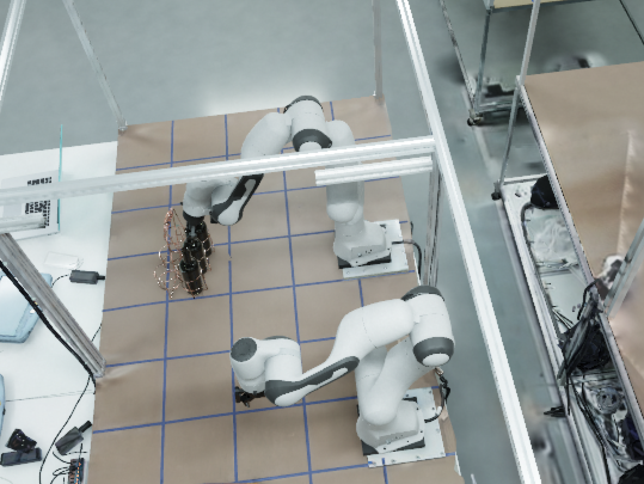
Check if the spot at <382, 144> is closer to camera than the spot at <513, 231>.
(A) Yes
(B) No
A
Tell me if the spot at <394, 360> is nearer to the camera than 3.3 feet.
(A) Yes
(B) No
B
please estimate depth for the spot at <98, 396>
(A) 18.0 feet
(B) 8.2 feet
B
What distance is the spot at <105, 411> from the camera at?
(A) 4.7 feet
(B) 8.1 feet
B
